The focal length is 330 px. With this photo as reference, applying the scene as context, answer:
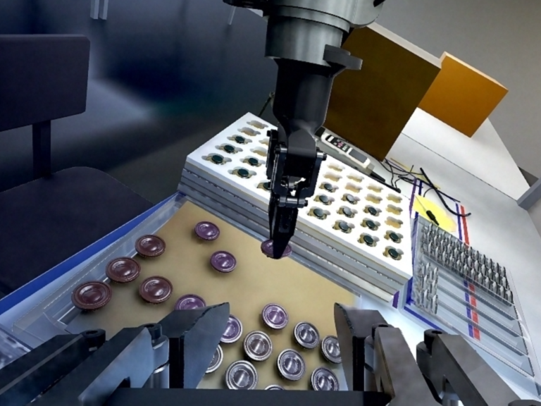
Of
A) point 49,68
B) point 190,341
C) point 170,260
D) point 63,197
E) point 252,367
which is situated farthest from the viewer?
point 63,197

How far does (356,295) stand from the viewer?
1.557 ft

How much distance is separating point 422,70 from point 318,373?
31.89 inches

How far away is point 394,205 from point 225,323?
0.579 metres

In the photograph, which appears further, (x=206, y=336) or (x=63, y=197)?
(x=63, y=197)

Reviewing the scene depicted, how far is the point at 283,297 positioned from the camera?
426mm

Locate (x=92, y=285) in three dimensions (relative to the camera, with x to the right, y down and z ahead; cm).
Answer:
(-17.1, 8.0, 34.4)

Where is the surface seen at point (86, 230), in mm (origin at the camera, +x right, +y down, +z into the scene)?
(-406, 61, 794)

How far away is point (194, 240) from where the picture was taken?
0.447m

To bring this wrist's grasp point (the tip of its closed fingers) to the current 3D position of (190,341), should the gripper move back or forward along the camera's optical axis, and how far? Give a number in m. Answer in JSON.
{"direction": "back", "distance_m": 0.051}

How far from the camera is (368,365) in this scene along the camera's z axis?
0.085 meters

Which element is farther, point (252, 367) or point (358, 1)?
point (252, 367)

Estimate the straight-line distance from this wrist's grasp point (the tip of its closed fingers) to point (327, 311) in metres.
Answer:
0.303

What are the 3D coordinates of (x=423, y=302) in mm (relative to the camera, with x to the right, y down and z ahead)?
(262, 170, 547)

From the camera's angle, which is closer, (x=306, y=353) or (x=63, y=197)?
(x=306, y=353)

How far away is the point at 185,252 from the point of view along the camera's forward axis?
427 mm

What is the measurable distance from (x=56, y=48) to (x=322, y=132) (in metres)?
0.583

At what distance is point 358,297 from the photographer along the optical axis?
0.474 meters

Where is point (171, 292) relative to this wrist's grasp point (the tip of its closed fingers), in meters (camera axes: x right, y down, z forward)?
(-0.109, 0.045, 0.210)

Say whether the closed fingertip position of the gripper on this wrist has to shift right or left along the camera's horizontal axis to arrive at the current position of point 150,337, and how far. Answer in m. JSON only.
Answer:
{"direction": "left", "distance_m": 0.035}

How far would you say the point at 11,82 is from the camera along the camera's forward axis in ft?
2.138

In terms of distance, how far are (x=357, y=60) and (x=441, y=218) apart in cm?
72.4

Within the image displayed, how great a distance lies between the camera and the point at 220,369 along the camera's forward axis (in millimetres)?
333

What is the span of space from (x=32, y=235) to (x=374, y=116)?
88.2 cm

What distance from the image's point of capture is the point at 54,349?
7.2 cm

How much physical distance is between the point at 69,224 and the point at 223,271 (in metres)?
0.542

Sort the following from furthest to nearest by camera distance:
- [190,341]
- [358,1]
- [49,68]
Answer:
[49,68], [358,1], [190,341]
